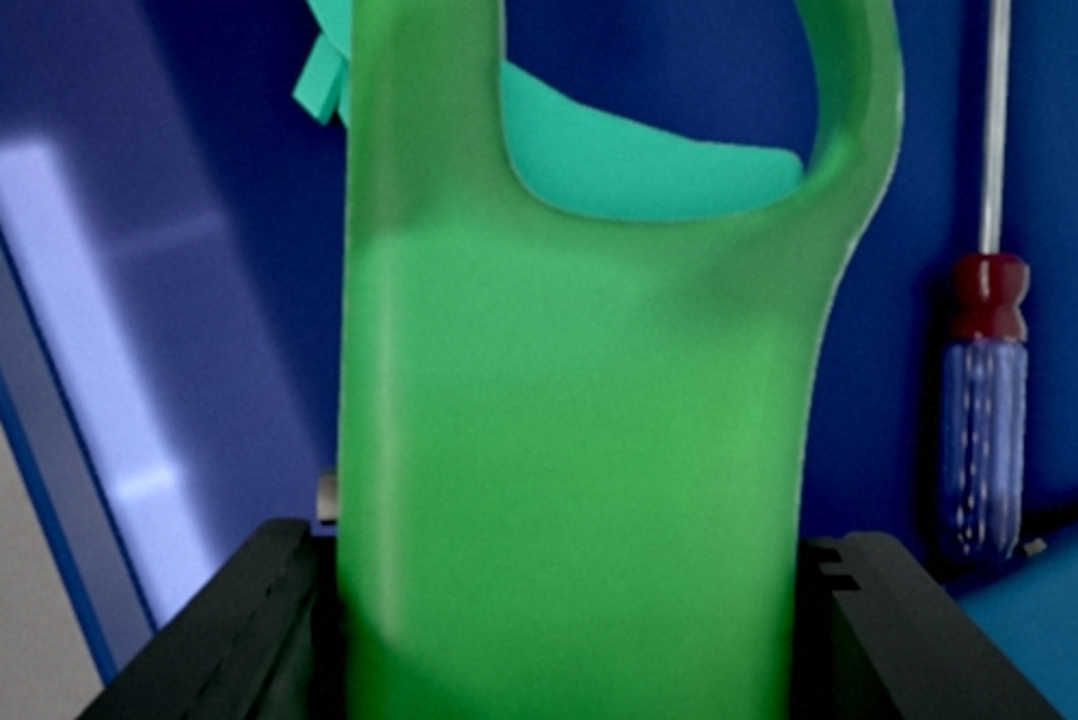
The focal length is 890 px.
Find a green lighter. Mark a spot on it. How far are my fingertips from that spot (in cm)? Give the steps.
Where the fingertips would meet: at (576, 622), depth ≈ 6.9 cm
Green lighter: at (480, 576), depth ≈ 6.0 cm
Forward = object depth - fingertip depth = 6.0 - 6.9 = -0.9 cm
Right of the fingertips ≈ -0.7 cm
Down from the fingertips ≈ -0.6 cm
Total distance = √(forward² + right² + down²) = √((-0.9)² + (-0.7)² + (-0.6)²) = 1.3 cm
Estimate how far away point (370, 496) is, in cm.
6.1
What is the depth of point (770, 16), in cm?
16.7
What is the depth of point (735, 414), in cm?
6.2
